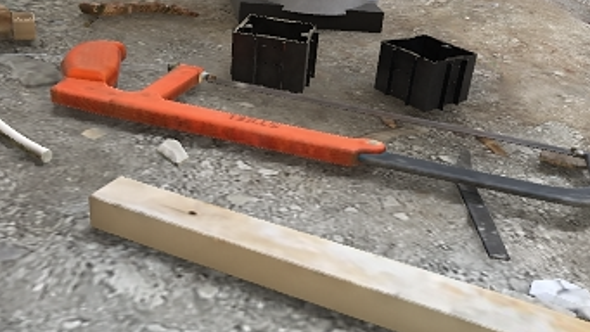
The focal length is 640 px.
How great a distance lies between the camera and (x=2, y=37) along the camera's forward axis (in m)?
0.574

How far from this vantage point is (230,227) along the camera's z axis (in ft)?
1.076

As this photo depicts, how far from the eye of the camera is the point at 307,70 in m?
0.576

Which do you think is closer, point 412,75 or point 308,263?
point 308,263

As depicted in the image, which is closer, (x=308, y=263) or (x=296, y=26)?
(x=308, y=263)

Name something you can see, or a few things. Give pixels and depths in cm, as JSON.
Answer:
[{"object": "black plastic electrical box", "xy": [414, 59], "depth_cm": 54.6}, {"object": "orange handled hacksaw", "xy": [97, 70], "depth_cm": 50.6}]

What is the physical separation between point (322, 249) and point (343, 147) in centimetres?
12.8

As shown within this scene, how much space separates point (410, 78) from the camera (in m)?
0.554

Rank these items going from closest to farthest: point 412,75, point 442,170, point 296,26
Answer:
point 442,170, point 412,75, point 296,26

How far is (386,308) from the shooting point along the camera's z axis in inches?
11.50

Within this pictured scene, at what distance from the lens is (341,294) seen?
0.300m

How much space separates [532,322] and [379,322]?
0.069 metres

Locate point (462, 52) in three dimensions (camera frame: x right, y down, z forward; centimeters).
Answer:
(15.7, -10.5, 58.4)

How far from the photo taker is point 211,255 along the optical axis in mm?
325

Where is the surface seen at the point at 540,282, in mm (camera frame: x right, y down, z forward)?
(134, 64, 335)

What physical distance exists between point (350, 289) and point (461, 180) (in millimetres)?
153

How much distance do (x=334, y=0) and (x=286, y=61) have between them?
21.2 cm

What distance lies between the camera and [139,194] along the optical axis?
13.77 inches
